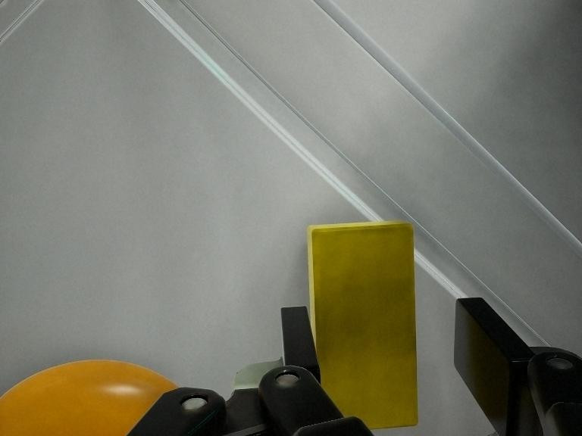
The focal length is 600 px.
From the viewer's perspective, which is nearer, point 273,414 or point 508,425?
point 273,414

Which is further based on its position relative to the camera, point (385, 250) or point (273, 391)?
point (385, 250)

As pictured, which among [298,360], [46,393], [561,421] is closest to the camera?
[561,421]

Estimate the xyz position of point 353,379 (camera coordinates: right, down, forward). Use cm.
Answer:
(1.8, 4.6, 17.1)

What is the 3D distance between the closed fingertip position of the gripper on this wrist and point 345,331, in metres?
0.009

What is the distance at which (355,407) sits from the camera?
17.1 centimetres

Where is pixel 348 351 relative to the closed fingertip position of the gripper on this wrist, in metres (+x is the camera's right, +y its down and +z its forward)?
(-0.008, 0.004, 0.001)

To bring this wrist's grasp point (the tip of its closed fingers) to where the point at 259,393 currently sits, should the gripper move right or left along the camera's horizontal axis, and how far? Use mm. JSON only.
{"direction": "left", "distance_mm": 31}

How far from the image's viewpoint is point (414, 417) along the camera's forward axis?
0.17 m

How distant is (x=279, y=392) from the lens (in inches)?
4.48

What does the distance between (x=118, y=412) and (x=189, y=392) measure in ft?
0.19

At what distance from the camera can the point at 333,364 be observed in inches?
6.68

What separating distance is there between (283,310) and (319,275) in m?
0.02

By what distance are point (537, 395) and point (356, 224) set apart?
74mm

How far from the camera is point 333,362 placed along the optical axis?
17.0 cm

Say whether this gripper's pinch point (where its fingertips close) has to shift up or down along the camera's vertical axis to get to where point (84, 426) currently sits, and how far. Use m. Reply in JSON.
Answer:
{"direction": "down", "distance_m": 0.023}

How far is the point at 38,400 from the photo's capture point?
162 mm

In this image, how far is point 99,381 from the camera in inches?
6.51

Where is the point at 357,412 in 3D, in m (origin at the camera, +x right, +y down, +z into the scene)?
(0.019, 0.056, 0.171)

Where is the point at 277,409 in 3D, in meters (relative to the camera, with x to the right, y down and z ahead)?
(-0.002, 0.035, 0.109)

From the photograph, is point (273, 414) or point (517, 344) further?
point (517, 344)

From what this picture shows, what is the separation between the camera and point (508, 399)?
13.1 centimetres

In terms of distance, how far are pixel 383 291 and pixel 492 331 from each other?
0.04 m

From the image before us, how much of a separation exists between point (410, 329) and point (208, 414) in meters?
0.08

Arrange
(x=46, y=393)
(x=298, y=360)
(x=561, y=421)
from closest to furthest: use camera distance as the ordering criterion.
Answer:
(x=561, y=421)
(x=298, y=360)
(x=46, y=393)

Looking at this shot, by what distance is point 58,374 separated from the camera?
0.546 ft
